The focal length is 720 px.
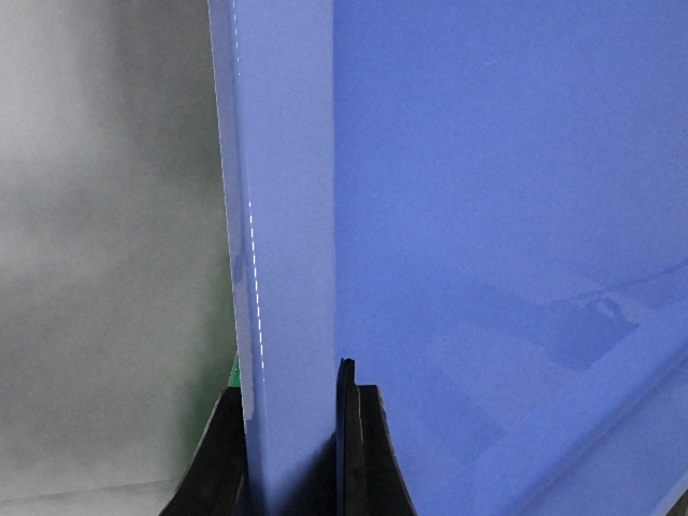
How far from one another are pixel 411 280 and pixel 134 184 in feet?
0.42

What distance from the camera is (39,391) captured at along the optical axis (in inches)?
9.49

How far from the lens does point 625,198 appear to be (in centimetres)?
20.9

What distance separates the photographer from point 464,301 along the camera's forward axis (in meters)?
0.17

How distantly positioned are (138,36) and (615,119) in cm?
14.5

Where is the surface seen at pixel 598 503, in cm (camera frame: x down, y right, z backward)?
(8.3, 8.6, -24.4)

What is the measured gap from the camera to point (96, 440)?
0.26 m

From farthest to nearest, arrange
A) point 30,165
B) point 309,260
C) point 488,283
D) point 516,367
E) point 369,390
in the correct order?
point 30,165
point 516,367
point 488,283
point 369,390
point 309,260

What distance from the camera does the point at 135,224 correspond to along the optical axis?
0.24m

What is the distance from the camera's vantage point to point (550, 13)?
0.489ft

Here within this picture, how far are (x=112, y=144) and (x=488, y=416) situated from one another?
0.14 m

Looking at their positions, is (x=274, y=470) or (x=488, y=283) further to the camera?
(x=488, y=283)

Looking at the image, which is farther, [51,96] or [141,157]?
[141,157]

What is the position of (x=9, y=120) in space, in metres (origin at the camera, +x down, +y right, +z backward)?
(-0.040, -0.096, -0.212)

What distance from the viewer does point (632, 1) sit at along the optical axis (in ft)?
0.56

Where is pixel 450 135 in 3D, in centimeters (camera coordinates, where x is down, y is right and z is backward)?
(-2.4, 2.1, -14.0)

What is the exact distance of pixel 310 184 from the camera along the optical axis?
0.08m

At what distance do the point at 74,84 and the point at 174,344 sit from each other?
0.324 ft

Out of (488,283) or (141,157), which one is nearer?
(488,283)

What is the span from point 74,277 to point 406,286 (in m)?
0.13

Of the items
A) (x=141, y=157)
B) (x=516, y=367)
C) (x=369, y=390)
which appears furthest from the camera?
(x=141, y=157)

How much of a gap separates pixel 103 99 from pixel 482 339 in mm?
138

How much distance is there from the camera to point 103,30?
221 millimetres
